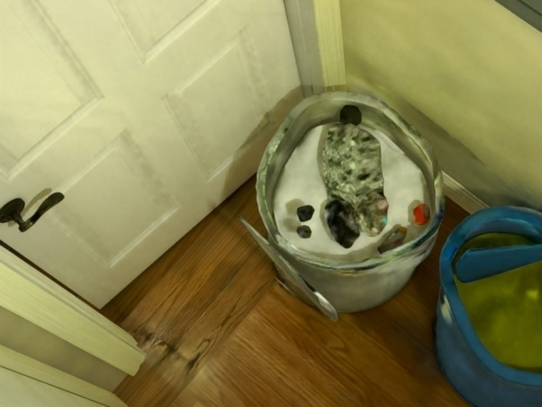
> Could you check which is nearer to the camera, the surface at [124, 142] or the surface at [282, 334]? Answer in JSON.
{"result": "surface at [124, 142]"}
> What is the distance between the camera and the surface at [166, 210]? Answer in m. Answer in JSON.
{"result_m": 2.85}
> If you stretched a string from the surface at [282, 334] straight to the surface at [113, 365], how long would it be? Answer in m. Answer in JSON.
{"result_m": 0.48}
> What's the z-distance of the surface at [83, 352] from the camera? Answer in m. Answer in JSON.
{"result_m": 2.56}
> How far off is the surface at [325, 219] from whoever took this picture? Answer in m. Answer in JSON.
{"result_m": 2.66}
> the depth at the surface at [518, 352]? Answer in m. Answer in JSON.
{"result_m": 2.58}
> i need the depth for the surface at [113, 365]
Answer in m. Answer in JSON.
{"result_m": 2.83}
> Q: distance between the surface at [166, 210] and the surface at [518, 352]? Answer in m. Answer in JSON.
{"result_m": 0.97}
